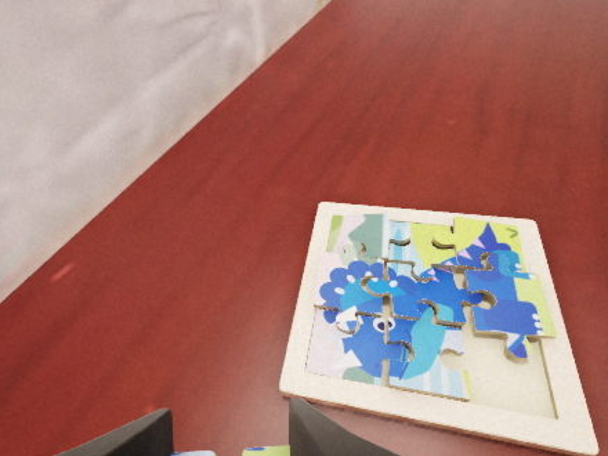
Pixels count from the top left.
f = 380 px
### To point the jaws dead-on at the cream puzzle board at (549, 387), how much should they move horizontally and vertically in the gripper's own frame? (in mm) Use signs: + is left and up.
(-113, -15)

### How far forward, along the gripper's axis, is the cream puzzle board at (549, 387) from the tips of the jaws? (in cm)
4.6

